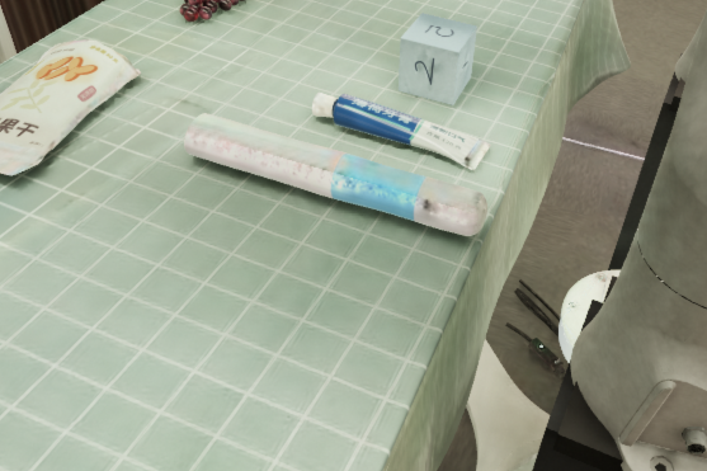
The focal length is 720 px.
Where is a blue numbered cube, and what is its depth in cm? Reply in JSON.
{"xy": [436, 38], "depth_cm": 81.0}
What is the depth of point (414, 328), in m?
0.59
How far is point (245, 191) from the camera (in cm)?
69.6
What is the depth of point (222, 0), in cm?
94.9
